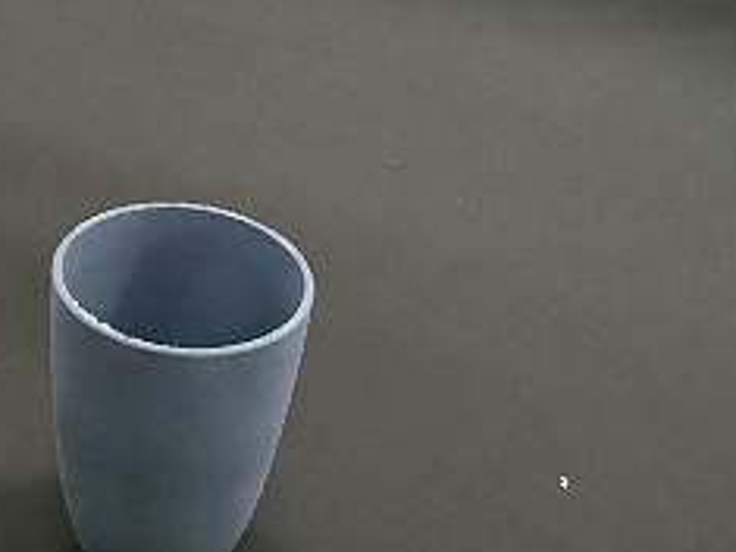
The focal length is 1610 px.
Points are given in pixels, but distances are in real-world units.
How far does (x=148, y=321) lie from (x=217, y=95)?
0.927ft

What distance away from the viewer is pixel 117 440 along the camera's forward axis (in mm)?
467

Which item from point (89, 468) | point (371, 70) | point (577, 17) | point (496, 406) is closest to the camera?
point (89, 468)

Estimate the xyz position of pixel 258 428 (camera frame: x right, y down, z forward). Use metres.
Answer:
(-0.033, 0.045, 0.476)

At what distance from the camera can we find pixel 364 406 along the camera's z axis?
60.9 cm

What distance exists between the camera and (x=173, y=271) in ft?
1.70

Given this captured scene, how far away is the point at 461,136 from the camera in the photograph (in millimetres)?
794

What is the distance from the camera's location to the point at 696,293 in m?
0.71

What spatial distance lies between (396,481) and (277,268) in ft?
0.37

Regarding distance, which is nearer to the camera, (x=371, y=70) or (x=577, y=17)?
(x=371, y=70)

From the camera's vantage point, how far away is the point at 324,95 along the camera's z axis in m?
0.81

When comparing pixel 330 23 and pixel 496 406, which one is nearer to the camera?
pixel 496 406

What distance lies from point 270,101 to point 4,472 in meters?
0.30

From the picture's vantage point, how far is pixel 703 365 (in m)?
0.67

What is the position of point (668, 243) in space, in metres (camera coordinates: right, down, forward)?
(0.139, -0.015, 0.742)

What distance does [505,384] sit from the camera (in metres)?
0.63

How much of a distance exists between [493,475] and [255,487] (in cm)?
12.0
